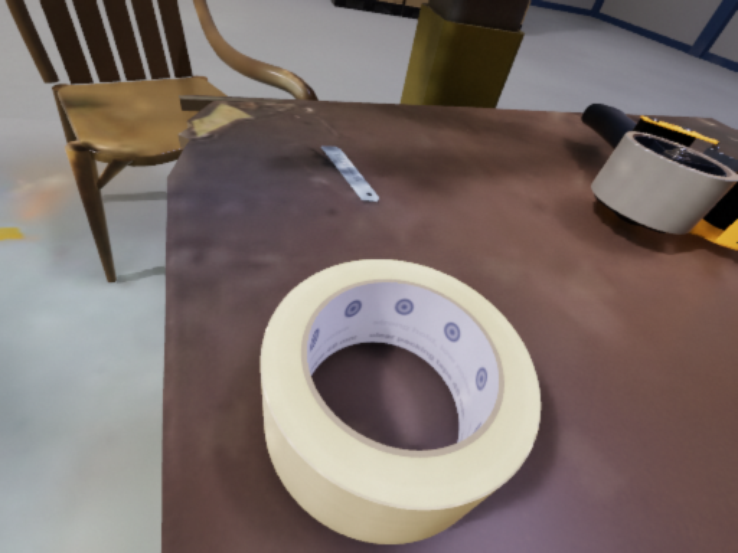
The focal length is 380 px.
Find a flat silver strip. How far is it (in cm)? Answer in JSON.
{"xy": [333, 154], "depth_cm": 35.0}
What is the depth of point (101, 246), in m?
1.02
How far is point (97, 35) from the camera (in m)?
1.07
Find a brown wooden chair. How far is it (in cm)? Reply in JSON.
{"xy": [111, 136], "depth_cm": 92.2}
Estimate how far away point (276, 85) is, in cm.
72.3
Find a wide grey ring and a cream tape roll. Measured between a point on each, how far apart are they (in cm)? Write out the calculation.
Wide grey ring: at (669, 210), depth ≈ 29.0 cm
Cream tape roll: at (381, 487), depth ≈ 11.1 cm
Offset in the image plane ≈ 25.5 cm
Depth offset = 29.0 - 11.1 = 17.9 cm
Total distance = sqrt(offset in the image plane^2 + depth offset^2) = sqrt(25.5^2 + 17.9^2) = 31.2 cm
